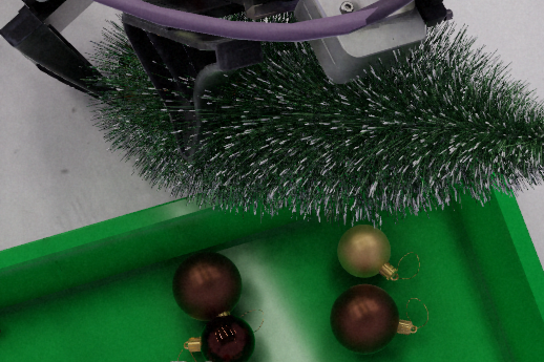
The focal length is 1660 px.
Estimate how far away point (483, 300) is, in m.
0.97
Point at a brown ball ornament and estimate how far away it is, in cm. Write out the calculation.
Location: (368, 319)
Opposite edges: (341, 292), (387, 345)
Size in pixels = √((387 - 341)² + (345 - 292)²) = 70 px
Real size ≈ 3.9 cm
Distance from the camera = focal length × real size / size in pixels = 1660 × 3.9 / 70 = 92.5 cm
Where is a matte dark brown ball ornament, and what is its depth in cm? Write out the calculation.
Location: (211, 274)
Opposite edges: (173, 295), (240, 275)
Size in pixels = √((240 - 173)² + (295 - 275)²) = 70 px
Real size ≈ 3.9 cm
Distance from the camera = focal length × real size / size in pixels = 1660 × 3.9 / 70 = 92.5 cm
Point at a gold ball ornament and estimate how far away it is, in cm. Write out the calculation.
Location: (353, 249)
Opposite edges: (337, 248), (390, 253)
Size in pixels = √((390 - 337)² + (253 - 248)²) = 53 px
Real size ≈ 3.1 cm
Distance from the camera = focal length × real size / size in pixels = 1660 × 3.1 / 53 = 97.1 cm
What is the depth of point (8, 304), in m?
0.96
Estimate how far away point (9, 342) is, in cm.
95.3
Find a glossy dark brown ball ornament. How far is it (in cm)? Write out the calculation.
Location: (221, 340)
Opposite edges: (207, 360), (246, 322)
Size in pixels = √((246 - 207)² + (360 - 322)²) = 54 px
Real size ≈ 3.1 cm
Distance from the camera = focal length × real size / size in pixels = 1660 × 3.1 / 54 = 95.3 cm
